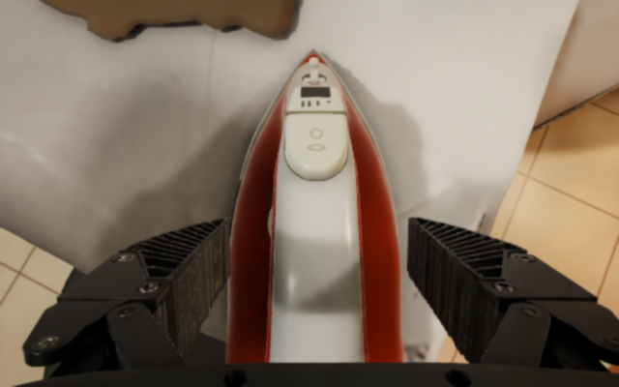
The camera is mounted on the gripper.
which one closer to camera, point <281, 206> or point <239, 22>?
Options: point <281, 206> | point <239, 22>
point <281, 206>
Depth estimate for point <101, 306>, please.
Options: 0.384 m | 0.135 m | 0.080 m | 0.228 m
0.080 m
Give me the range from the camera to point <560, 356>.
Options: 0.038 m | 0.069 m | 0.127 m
0.069 m
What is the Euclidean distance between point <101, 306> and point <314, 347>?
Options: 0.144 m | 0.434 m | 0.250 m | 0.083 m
0.083 m
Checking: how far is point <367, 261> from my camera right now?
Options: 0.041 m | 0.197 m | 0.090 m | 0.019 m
0.197 m
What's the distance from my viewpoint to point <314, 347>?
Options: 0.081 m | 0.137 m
0.137 m
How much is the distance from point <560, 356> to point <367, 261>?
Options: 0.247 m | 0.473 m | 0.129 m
0.129 m
